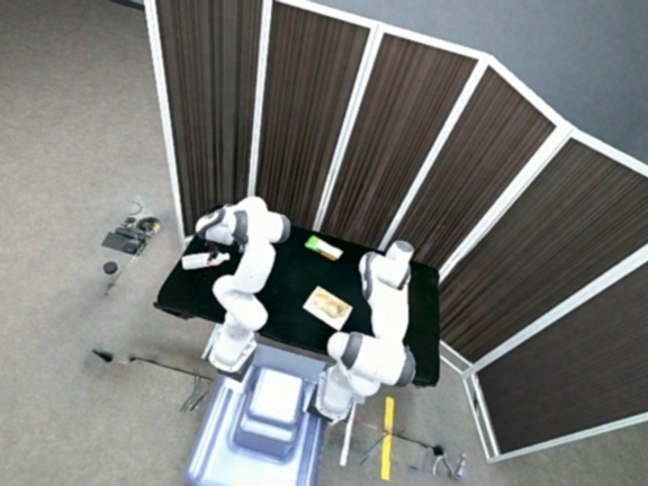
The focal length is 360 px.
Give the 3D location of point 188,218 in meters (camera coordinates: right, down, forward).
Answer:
(-0.939, -0.166, 2.486)

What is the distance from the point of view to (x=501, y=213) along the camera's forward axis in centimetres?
176.0

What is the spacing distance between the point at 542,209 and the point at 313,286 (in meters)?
1.140

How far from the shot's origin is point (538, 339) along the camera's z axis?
195.9 centimetres

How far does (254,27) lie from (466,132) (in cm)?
118.0

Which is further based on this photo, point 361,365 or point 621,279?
point 621,279

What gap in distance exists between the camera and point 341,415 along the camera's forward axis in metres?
1.527

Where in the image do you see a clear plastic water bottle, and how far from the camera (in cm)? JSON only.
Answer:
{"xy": [197, 260], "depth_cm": 179.7}

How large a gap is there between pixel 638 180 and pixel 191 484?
7.197 feet

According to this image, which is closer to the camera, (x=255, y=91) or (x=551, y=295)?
(x=551, y=295)

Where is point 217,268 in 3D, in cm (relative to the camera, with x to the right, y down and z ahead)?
(-55.1, 13.1, 186.2)

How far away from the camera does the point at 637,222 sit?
144.4cm

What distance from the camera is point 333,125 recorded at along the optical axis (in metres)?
2.103

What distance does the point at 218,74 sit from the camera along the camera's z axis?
1821 mm

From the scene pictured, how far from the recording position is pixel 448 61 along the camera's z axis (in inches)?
69.27

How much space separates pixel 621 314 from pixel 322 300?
1.297m

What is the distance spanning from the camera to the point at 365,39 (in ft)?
5.701

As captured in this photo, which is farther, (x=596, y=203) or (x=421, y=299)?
(x=421, y=299)
